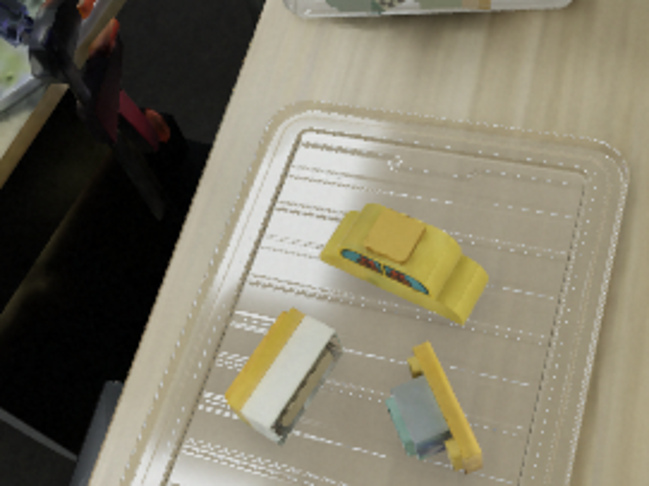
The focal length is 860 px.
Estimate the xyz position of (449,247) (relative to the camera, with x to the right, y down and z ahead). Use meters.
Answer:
(0.068, 0.003, 0.470)

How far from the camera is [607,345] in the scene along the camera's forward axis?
46.5cm

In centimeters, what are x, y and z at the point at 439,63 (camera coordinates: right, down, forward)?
(7.7, -12.1, 58.2)

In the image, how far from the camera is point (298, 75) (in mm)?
600

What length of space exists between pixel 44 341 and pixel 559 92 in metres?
0.62

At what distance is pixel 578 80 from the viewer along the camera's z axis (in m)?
0.55

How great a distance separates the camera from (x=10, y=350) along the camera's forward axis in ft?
2.88

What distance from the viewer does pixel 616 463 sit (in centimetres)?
43.4

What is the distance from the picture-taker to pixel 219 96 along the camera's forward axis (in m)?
1.69

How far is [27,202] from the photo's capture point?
91.3 centimetres

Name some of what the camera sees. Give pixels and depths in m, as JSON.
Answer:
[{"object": "yellow toy block", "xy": [377, 247], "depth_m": 0.467}]

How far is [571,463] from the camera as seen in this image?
0.43m

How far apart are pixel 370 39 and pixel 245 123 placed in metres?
0.11
